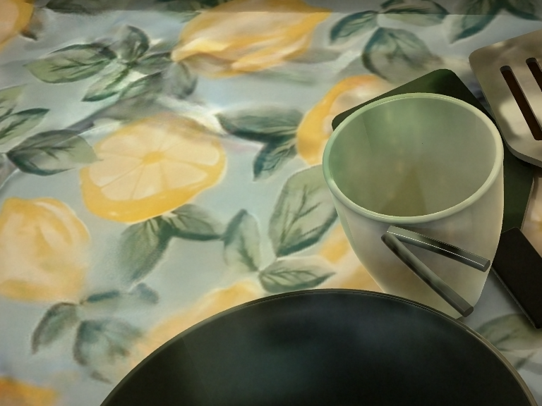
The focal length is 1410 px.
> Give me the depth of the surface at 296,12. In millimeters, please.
820 mm.
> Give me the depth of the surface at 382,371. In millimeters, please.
594 mm.
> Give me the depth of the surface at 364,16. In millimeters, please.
805 mm.
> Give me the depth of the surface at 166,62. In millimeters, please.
814 mm.
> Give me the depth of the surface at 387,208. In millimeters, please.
654 mm.
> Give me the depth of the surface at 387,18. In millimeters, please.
799 mm.
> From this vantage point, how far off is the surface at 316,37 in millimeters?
801 mm.
